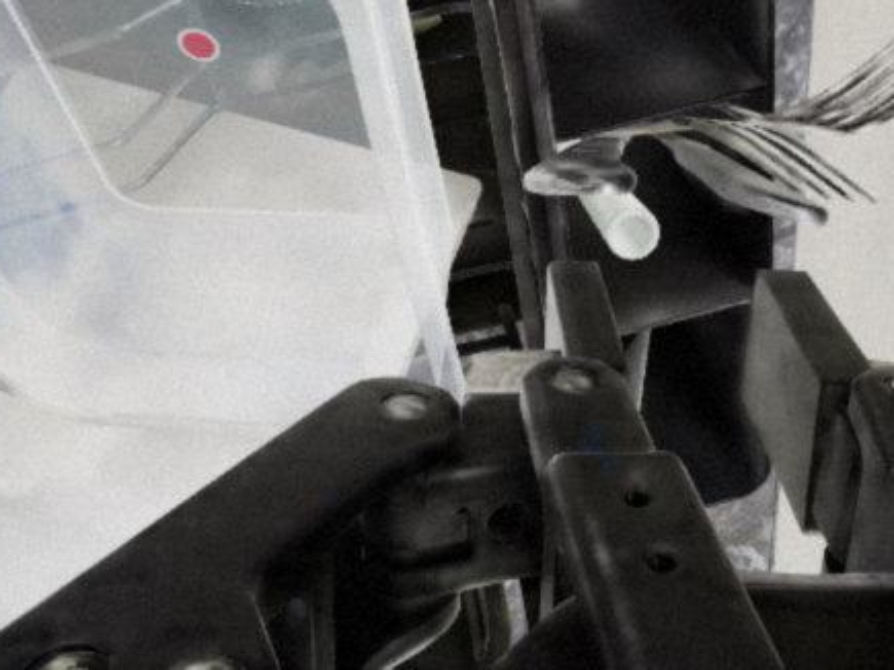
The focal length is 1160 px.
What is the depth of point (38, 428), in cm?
34.1
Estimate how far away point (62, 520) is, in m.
0.327
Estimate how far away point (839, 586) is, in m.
0.099
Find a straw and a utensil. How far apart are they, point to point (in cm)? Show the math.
Straw: at (627, 239), depth ≈ 22.8 cm
Utensil: at (586, 169), depth ≈ 21.2 cm
Difference across the image ≈ 1.5 cm
Depth difference = 22.8 - 21.2 = 1.6 cm
Straight-line distance = sqrt(difference across the image^2 + depth difference^2) = sqrt(1.5^2 + 1.6^2) = 2.2 cm
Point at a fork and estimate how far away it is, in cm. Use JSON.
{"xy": [806, 122], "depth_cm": 27.4}
